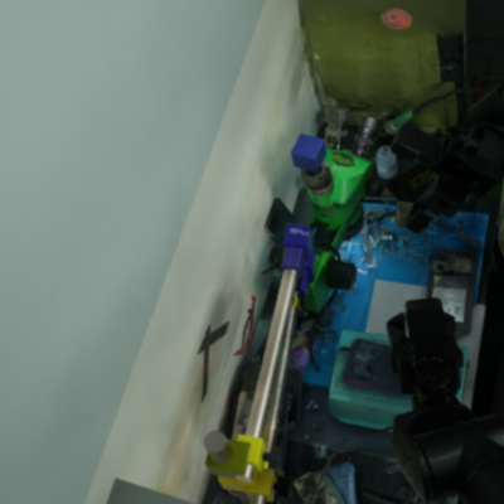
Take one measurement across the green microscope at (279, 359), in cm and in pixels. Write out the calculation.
Physical span ~ 61.2 cm
Edge pixels: (238, 497), (344, 148)
Span in the image = sqrt((344 - 238)**2 + (497 - 148)**2) = 365 px
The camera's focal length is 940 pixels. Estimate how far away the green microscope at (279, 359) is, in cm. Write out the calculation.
Distance = focal length * physical span / span in the image = 940 * 61.2 / 365 = 157.6 cm
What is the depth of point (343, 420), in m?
1.626
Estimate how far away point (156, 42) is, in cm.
116.6
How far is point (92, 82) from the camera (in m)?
1.031
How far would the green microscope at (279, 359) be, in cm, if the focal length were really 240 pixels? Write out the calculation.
Distance = focal length * physical span / span in the image = 240 * 61.2 / 365 = 40.2 cm
